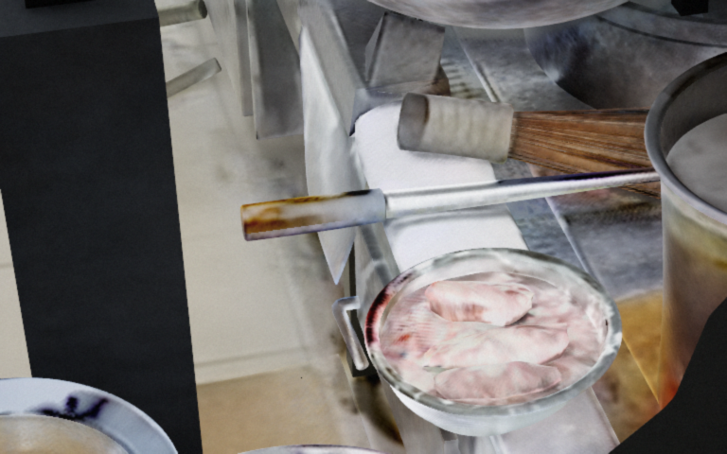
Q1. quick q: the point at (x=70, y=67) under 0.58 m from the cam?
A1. No.

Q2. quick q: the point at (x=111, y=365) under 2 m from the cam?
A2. Yes.

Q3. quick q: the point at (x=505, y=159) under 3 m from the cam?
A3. Yes.

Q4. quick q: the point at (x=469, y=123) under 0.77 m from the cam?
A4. No.

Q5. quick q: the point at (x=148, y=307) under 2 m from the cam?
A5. Yes.

